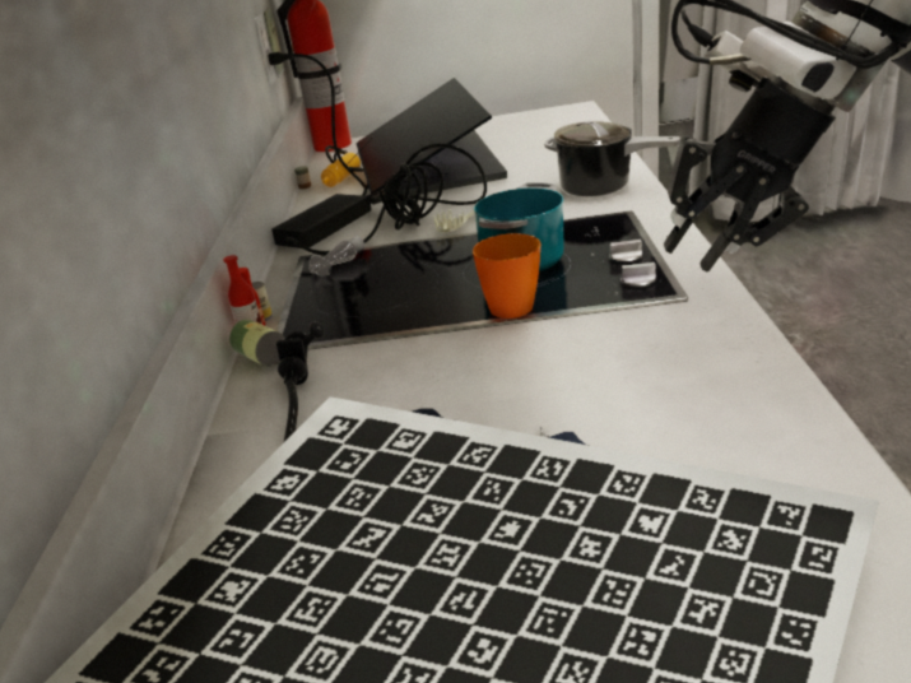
| breadth of the orange cup (centimeters) | 6.7 |
| true length of the orange cup (centimeters) | 10.1 |
| the orange cup/the black pot at x=604, y=177 farther from lens | black pot |
| more distant of the calibration board / the black power adapter at x=311, y=227 | black power adapter |
